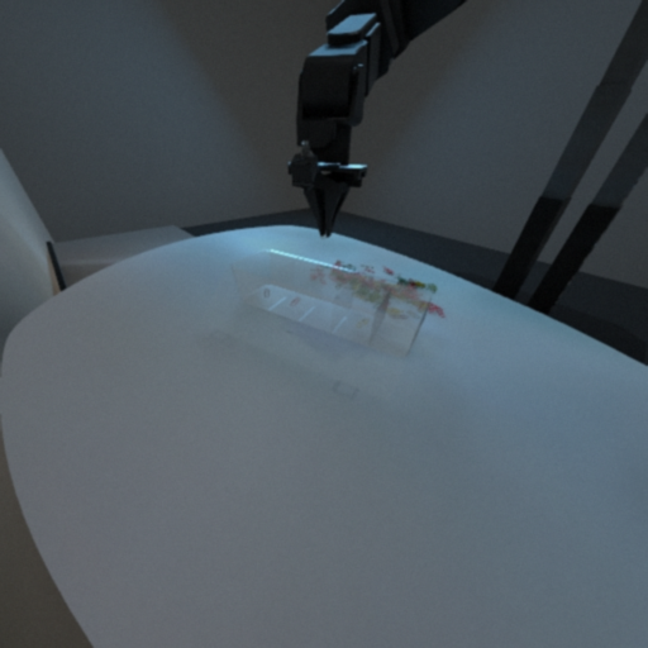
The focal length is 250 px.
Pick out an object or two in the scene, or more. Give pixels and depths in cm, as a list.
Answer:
- clear plastic organizer (257, 296): 33.5 cm

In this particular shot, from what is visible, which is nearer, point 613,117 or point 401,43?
point 401,43

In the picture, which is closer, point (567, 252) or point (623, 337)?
point (567, 252)

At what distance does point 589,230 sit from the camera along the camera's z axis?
0.567m

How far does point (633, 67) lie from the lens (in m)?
0.459

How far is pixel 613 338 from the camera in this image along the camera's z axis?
29.67 inches

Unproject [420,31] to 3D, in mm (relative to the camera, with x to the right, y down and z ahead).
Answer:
(186, -564, 485)

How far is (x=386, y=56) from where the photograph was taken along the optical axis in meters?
0.410

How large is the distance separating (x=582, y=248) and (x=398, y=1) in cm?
62.9

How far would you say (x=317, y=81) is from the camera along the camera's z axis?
292 millimetres

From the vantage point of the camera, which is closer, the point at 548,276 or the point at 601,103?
the point at 601,103

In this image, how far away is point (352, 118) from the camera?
0.304 m

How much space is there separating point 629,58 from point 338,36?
57.9 cm

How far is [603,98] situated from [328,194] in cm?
61.7

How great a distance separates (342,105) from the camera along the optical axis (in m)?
0.302

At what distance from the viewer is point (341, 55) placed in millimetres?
286

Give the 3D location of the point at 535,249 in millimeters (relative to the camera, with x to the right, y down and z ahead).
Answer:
(545, -190, 648)

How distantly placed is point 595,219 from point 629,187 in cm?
6.7
